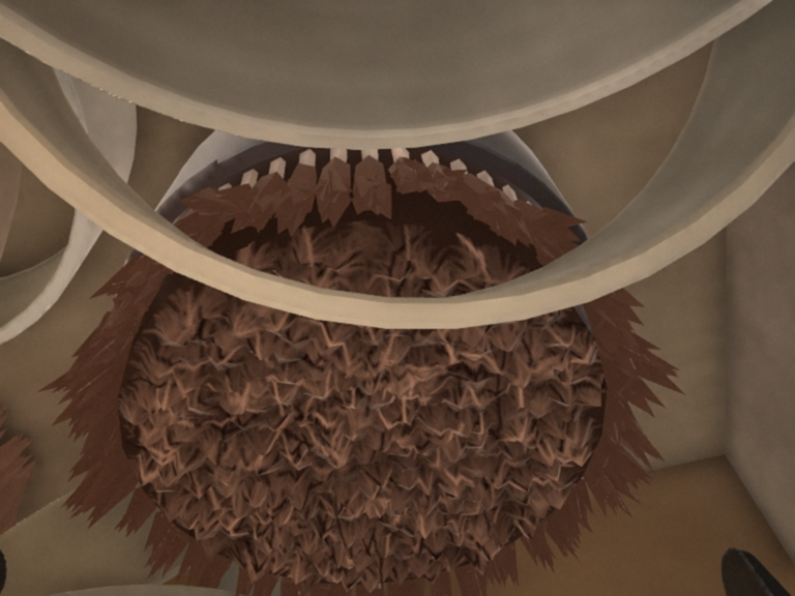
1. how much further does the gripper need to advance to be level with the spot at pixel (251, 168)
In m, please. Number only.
0.030
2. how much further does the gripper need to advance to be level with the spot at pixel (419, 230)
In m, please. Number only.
0.008
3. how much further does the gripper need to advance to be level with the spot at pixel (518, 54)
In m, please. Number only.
0.008
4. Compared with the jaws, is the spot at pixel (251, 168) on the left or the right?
left
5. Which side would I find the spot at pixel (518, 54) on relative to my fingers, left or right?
right
